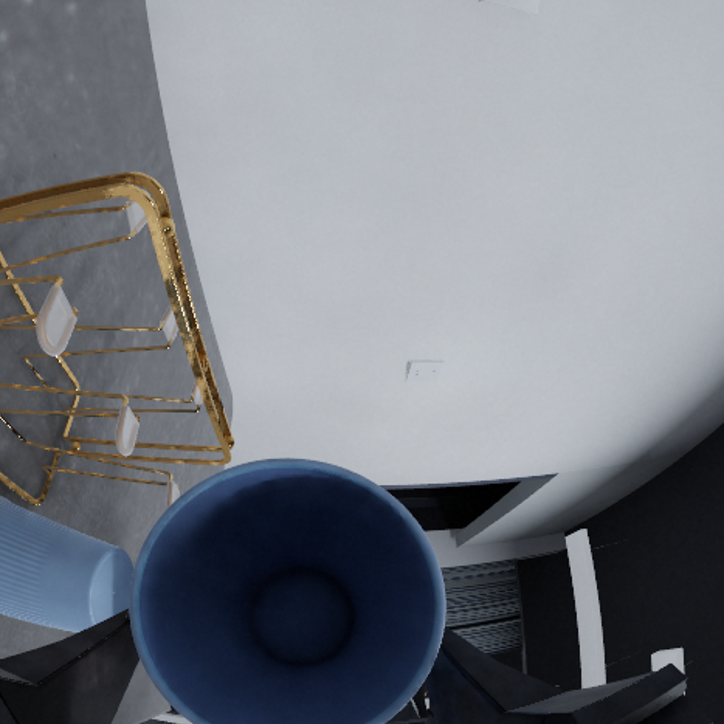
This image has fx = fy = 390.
range the blue cup at (x=250, y=571) to the point at (x=284, y=699) - 6.8 centimeters
depth diff the gold cup rack at (x=205, y=391) - the blue cup at (x=250, y=571) - 6.3 centimeters
the point at (x=81, y=293) depth (from camera) - 31.3 centimeters
